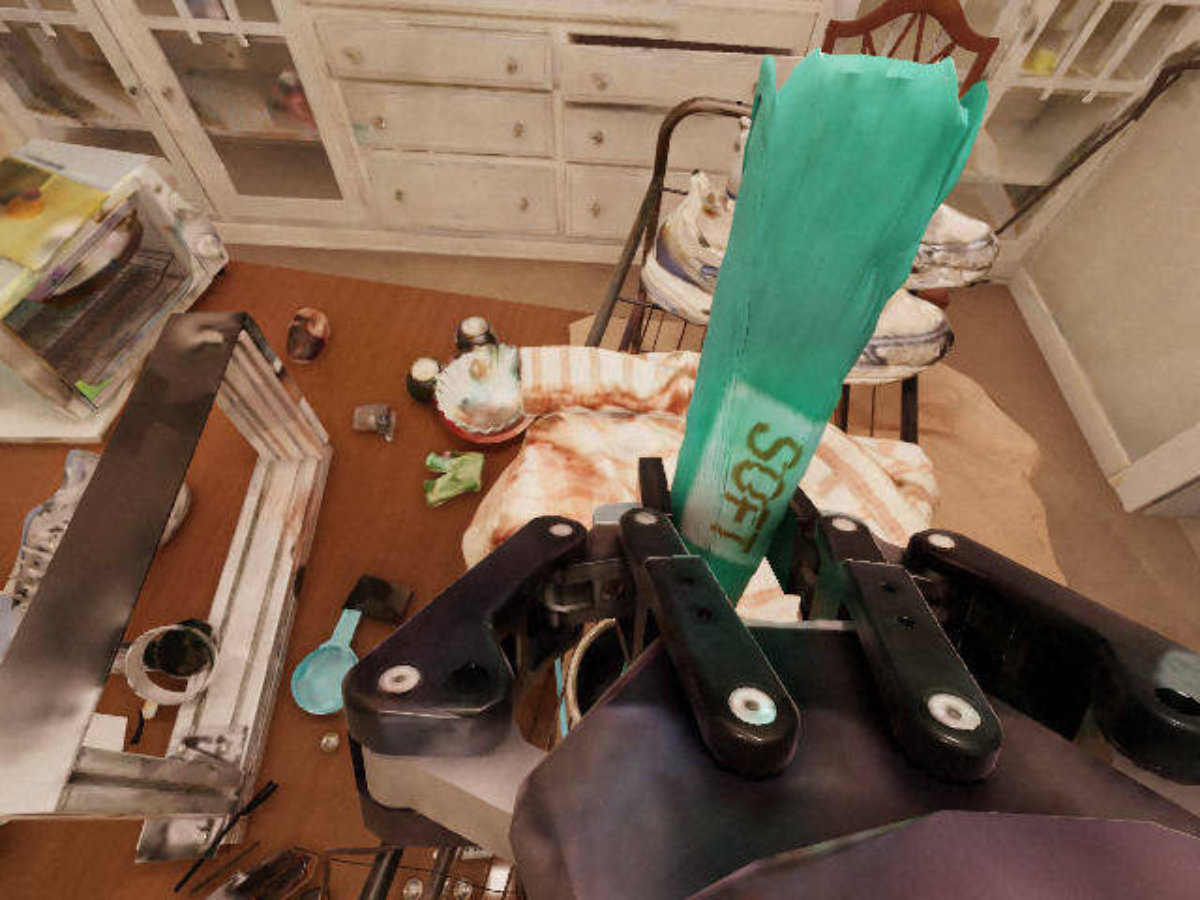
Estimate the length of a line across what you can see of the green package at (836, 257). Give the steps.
Actual size ≈ 9.4 cm
Edges: (780, 521), (879, 56)
Apparent size = √((879 - 780)² + (521 - 56)²) = 475 px
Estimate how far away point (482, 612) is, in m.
0.094
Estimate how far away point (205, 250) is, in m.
0.941
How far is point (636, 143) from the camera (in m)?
1.829
